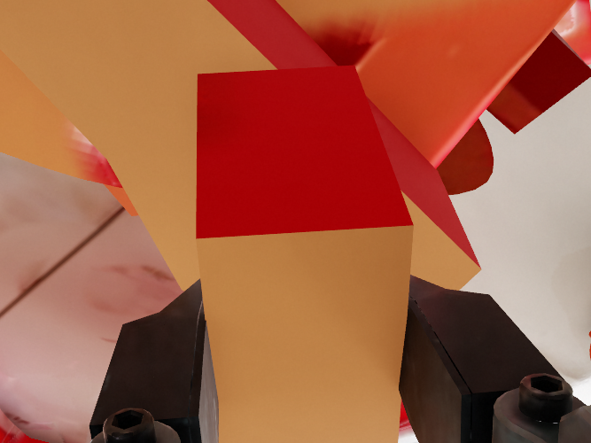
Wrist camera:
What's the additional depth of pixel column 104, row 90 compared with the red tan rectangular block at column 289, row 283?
approximately 48 millimetres
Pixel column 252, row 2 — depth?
approximately 165 millimetres
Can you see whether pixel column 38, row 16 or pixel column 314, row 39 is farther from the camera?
pixel column 314, row 39
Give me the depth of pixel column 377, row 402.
approximately 119 millimetres
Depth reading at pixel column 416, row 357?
approximately 101 millimetres
